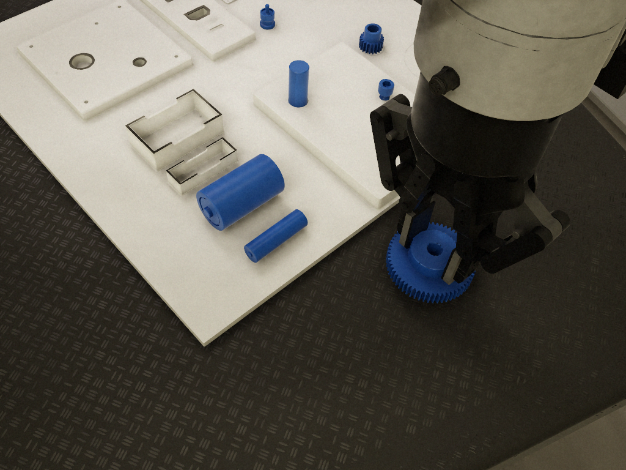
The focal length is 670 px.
How far does the camera sit from the blue gear at pixel column 373, row 40 (inches)? Digits only.
Answer: 23.9
At what distance from the camera does the blue peg at pixel column 298, row 95 appear (inches)? Digits only.
Answer: 21.3
Estimate the distance from the camera to the thin blue cylinder at pixel column 274, row 239. Answer in inches. Digits only.
Answer: 18.7
I'm trying to figure out if the spot at column 335, row 382 or the spot at column 543, row 130 is closer to the camera. Which?
Answer: spot at column 543, row 130
Estimate how far from the lens the large blue cylinder at pixel column 225, row 191 is. Answer in inches. Digits only.
Answer: 18.6
Compared with the spot at column 244, row 41, is the spot at column 530, row 7 farther from the camera? (yes/no)
Answer: no
Depth reading at the spot at column 351, row 59 (inches)? Digits only.
Answer: 23.2
Report the depth value at the spot at column 336, row 85. Answer in inches. Digits only.
Answer: 22.4
